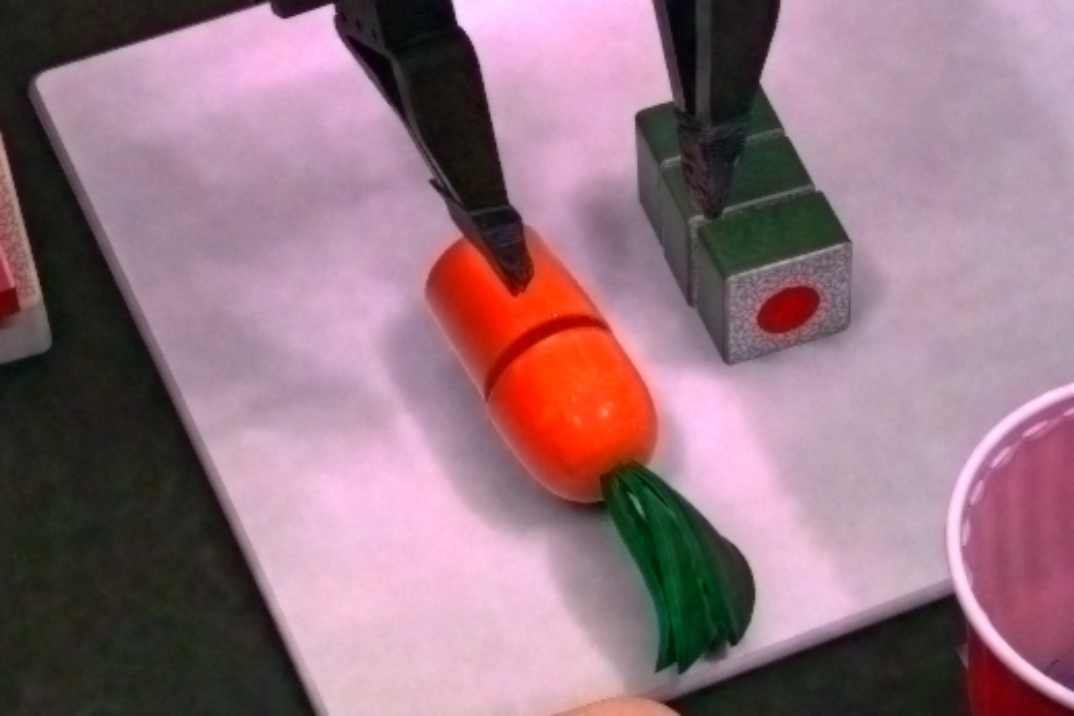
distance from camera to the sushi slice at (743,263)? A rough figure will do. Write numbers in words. thirty-seven inches
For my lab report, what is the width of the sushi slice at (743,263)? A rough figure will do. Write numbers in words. two inches
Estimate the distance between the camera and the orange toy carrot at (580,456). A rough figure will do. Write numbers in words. thirty-six inches
